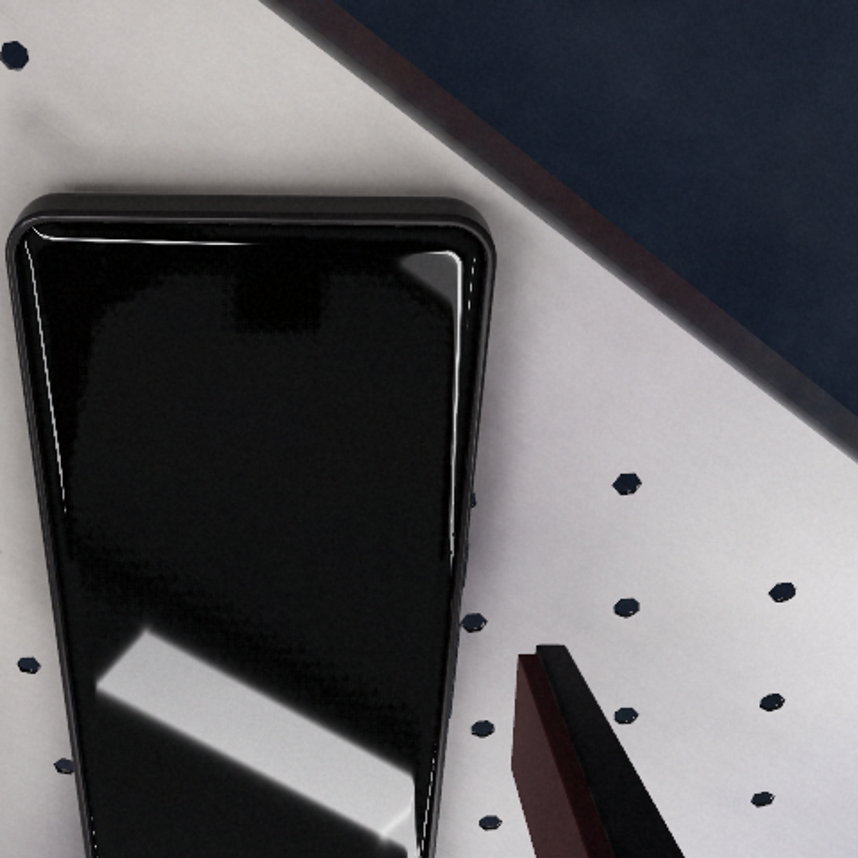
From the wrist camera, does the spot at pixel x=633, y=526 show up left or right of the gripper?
right
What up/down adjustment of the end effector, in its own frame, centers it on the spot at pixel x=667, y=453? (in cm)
3.4cm up
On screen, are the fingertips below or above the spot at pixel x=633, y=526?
below
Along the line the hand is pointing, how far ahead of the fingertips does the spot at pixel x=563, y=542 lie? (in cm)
1.8cm
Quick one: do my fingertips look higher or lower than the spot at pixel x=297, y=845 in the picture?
higher
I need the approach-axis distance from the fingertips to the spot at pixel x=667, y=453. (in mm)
13mm
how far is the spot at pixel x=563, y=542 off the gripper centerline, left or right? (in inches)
2.1in right
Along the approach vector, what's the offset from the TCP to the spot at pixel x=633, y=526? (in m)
0.017m
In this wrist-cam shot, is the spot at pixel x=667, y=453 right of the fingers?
yes
